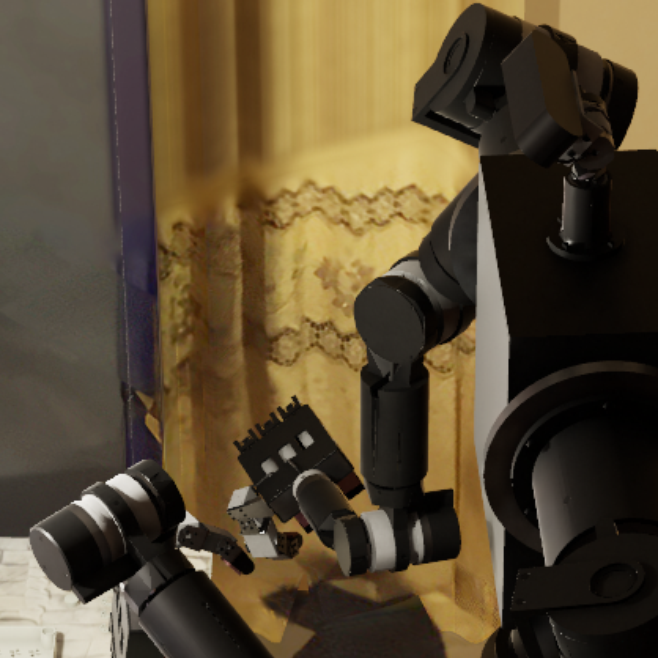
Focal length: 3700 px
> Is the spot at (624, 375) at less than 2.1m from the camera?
No.
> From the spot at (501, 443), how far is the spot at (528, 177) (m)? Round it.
0.3m.
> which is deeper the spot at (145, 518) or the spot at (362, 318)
The spot at (362, 318).
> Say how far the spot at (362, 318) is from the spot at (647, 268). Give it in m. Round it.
0.8m.
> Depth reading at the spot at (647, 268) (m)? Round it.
3.4m.
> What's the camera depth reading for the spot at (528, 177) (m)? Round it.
3.5m.
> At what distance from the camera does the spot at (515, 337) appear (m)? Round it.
3.3m.
